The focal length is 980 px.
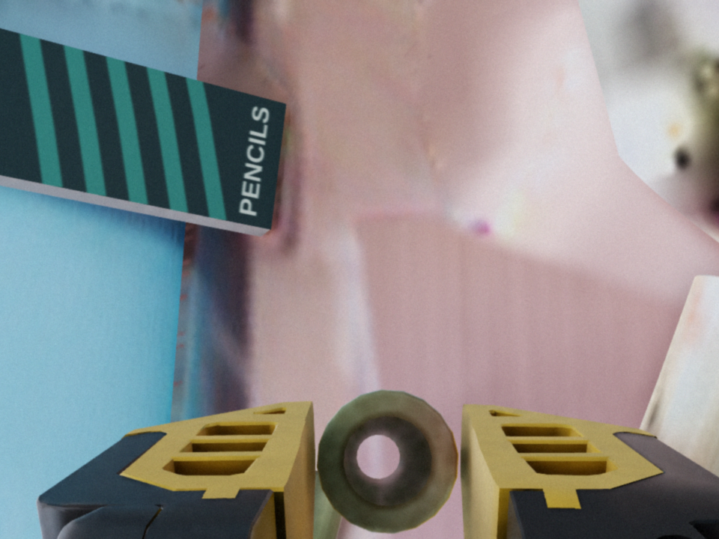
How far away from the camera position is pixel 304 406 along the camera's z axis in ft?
0.528

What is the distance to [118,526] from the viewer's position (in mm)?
95

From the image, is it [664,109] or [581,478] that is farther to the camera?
[664,109]

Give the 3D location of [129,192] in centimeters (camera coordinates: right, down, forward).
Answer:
(-9.5, -3.2, 40.9)

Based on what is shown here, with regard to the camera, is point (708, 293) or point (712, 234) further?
point (712, 234)

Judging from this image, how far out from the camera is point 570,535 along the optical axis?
3.93 inches

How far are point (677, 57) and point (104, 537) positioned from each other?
29.3cm

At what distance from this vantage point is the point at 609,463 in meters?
0.122

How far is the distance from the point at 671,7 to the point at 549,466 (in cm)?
26.3

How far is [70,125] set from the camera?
1.319 feet

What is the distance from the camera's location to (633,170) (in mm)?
334

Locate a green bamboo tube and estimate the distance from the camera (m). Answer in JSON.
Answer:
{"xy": [422, 469], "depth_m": 0.176}

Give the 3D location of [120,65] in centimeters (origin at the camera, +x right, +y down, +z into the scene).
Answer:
(-10.2, -8.7, 42.1)

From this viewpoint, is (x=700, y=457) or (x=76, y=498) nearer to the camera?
(x=76, y=498)

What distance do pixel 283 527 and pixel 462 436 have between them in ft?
0.209

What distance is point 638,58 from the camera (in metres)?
0.345

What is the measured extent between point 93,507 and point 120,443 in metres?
0.032

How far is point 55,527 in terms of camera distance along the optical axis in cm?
10.4

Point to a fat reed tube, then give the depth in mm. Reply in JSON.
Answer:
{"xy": [704, 419], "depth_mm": 268}
